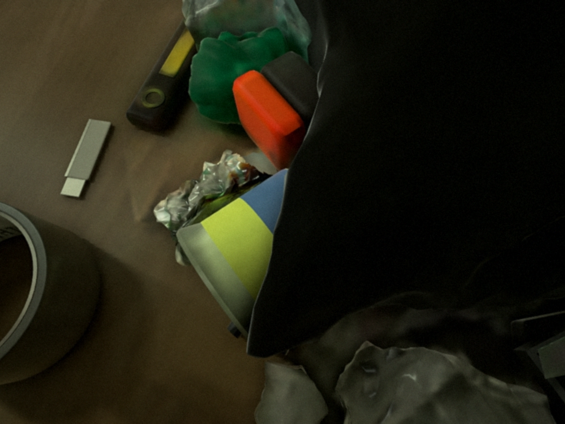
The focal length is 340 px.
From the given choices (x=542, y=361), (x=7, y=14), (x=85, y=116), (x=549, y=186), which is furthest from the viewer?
(x=7, y=14)

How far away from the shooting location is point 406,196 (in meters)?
0.135

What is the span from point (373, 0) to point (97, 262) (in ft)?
0.671

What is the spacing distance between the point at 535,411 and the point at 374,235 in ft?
0.361

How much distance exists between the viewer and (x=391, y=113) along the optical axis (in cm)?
12.8

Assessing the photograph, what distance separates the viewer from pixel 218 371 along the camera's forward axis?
0.189 meters

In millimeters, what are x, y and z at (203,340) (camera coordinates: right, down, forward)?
(-44, 72, 194)

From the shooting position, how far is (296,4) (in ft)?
0.640

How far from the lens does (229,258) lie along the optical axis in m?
0.144

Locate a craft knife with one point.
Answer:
(160, 79)

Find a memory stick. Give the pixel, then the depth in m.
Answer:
(84, 166), 0.230 m

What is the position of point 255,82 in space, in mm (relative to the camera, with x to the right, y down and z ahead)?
(-14, -70, 184)

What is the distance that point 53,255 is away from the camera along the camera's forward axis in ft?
0.564

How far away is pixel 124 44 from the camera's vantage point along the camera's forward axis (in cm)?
26.6

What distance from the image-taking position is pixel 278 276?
13.4cm

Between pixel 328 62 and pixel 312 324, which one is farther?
pixel 328 62

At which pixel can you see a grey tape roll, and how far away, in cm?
[56, 248], 17.6 cm

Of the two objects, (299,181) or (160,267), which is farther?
(160,267)

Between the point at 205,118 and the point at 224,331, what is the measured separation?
0.469ft

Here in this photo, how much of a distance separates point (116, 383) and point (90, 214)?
101mm
